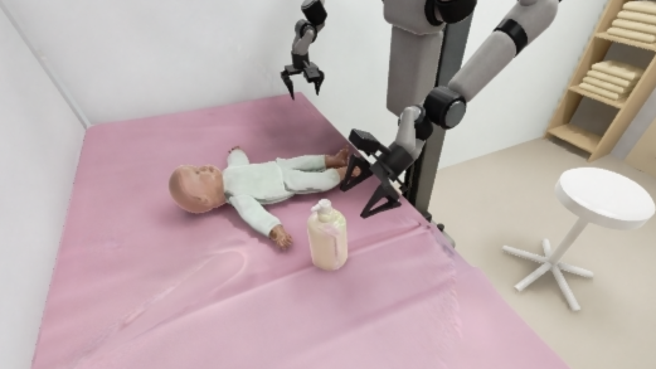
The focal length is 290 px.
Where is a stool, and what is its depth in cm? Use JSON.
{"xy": [592, 189], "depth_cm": 119.2}
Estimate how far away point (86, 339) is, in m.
0.54
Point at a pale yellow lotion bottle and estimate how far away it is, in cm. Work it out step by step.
Location: (328, 228)
Opposite edges: (308, 235), (346, 233)
Span in the image = √((346 - 308)² + (235 - 233)²) = 38 px
True span ≈ 7.5 cm
Depth = focal length · true span / span in the image = 290 · 7.5 / 38 = 57.2 cm
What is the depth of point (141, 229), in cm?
73.3
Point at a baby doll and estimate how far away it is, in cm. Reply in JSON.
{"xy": [208, 180], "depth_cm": 72.3}
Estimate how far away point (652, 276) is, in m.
1.62
